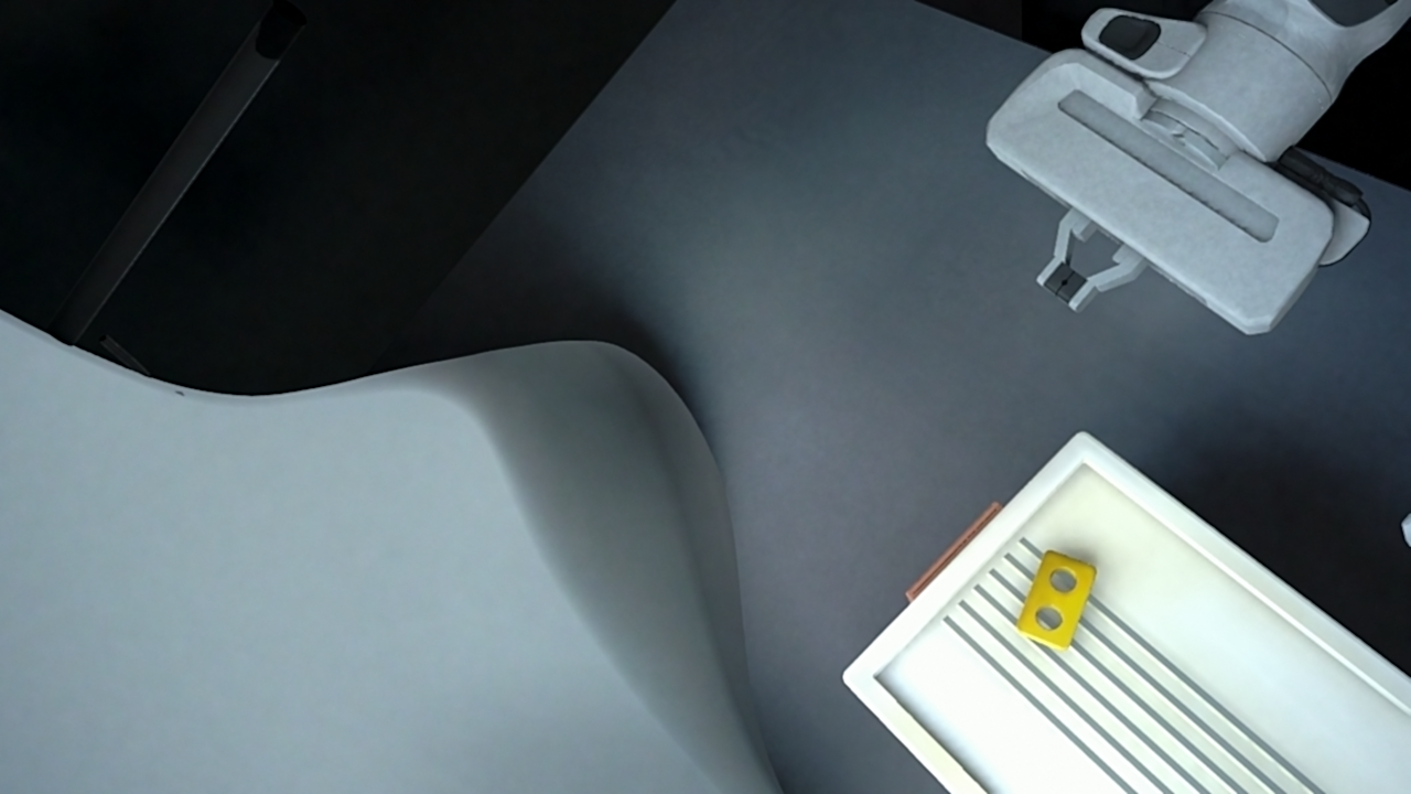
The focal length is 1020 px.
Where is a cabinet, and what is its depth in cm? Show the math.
Pixel: (923, 580)
Opposite edges: (908, 597), (999, 504)
Span in pixels = √((999 − 908)² + (597 − 504)²) = 130 px
True span ≈ 7.0 cm
Distance from the camera = focal length × true span ÷ span in pixels = 1020 × 7.0 ÷ 130 = 54.9 cm
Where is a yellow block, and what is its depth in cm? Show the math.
Pixel: (1072, 613)
Opposite edges: (1039, 642), (1072, 558)
Span in pixels = √((1072 − 1039)² + (642 − 558)²) = 90 px
True span ≈ 4.5 cm
Distance from the camera = focal length × true span ÷ span in pixels = 1020 × 4.5 ÷ 90 = 51.0 cm
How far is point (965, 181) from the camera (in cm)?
80.8
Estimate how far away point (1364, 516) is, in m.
0.64
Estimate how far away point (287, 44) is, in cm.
35.1
